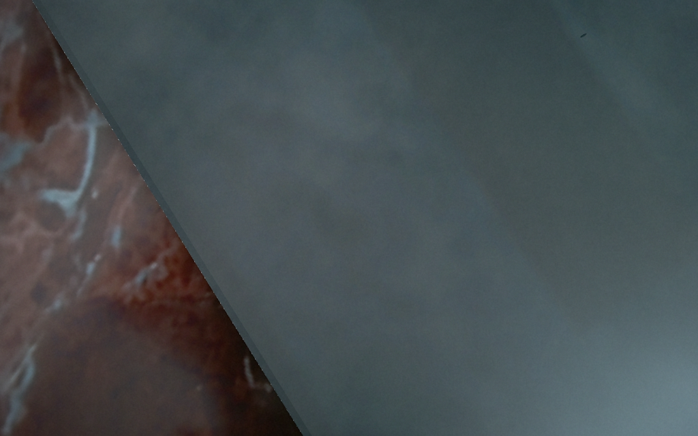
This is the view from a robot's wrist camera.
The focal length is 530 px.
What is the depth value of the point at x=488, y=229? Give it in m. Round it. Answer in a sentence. Looking through the camera, the point at x=488, y=229 is about 0.07 metres away.
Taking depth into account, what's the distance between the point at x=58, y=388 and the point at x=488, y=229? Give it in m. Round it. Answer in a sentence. The actual distance between the point at x=58, y=388 and the point at x=488, y=229 is close to 0.08 metres.
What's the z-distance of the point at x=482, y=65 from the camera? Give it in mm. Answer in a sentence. Seen from the camera, the point at x=482, y=65 lies at a depth of 75 millimetres.
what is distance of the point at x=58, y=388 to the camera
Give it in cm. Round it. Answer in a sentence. From where the picture was taken, the point at x=58, y=388 is about 10 centimetres away.
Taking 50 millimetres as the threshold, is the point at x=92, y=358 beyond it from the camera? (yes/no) Yes
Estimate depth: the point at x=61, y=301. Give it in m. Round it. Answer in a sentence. The point at x=61, y=301 is at a depth of 0.10 metres.
